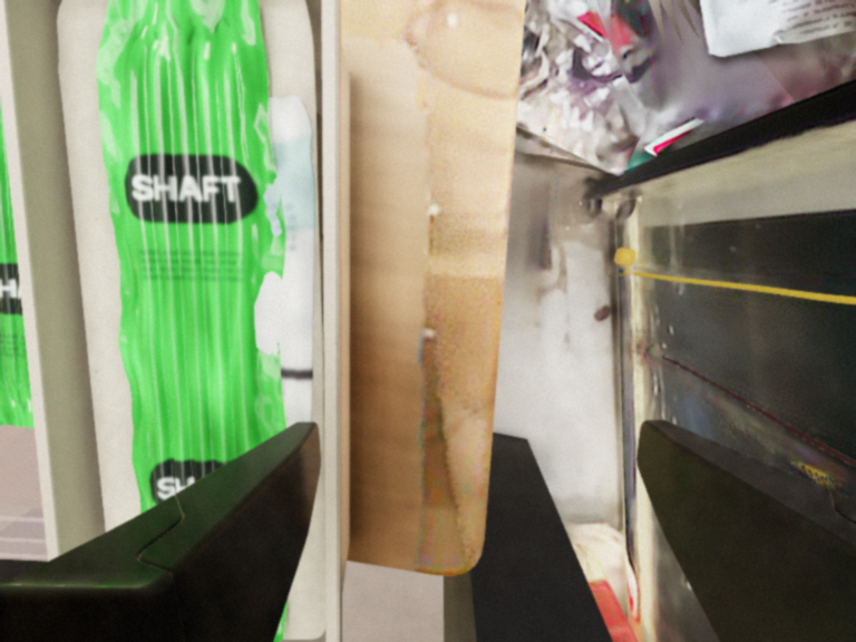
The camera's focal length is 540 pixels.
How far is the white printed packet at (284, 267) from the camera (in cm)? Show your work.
Physical size: about 11.2 cm
Opposite edges: (282, 396), (287, 96)
Size in pixels = sqrt((287 - 282)^2 + (396 - 96)^2) = 300 px
Distance = focal length * physical size / size in pixels = 540 * 11.2 / 300 = 20.2 cm
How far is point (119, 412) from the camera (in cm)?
21.6
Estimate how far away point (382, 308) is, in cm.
27.8
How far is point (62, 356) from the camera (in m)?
0.204
